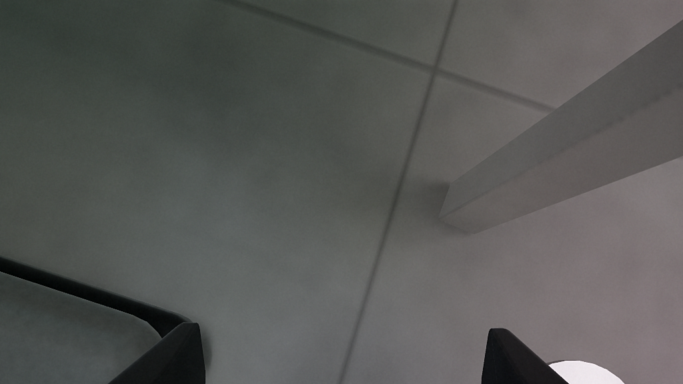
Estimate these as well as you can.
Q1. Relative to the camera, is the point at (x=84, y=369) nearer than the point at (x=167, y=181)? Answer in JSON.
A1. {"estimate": true}

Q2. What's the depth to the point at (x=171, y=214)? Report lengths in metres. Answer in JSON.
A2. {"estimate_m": 0.620}

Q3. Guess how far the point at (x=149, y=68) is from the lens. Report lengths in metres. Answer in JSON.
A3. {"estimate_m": 0.642}

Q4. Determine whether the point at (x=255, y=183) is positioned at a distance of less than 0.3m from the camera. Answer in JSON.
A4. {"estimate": false}

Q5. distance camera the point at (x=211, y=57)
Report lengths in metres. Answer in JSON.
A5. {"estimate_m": 0.650}

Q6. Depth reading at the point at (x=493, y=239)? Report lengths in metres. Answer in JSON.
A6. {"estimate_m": 0.648}

